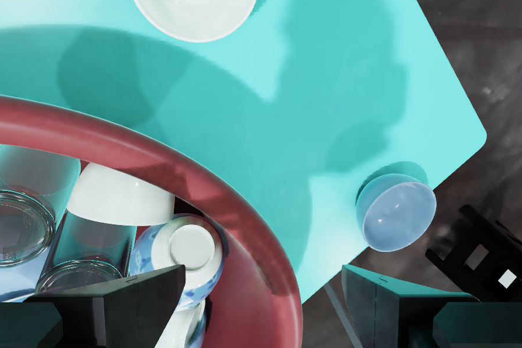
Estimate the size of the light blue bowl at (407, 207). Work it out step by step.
Real span ~ 9.5 cm
Edges: (358, 228), (432, 191)
Apparent span = sqrt((432 - 358)**2 + (228 - 191)**2) = 83 px
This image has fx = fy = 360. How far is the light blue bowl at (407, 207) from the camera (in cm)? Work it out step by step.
Depth = focal length * real span / apparent span = 360 * 9.5 / 83 = 41.2 cm
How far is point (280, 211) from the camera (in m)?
0.416
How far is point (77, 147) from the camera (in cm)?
16.9
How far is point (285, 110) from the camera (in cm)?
36.8
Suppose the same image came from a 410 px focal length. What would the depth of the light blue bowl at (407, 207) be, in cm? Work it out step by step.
Depth = focal length * real span / apparent span = 410 * 9.5 / 83 = 46.9 cm
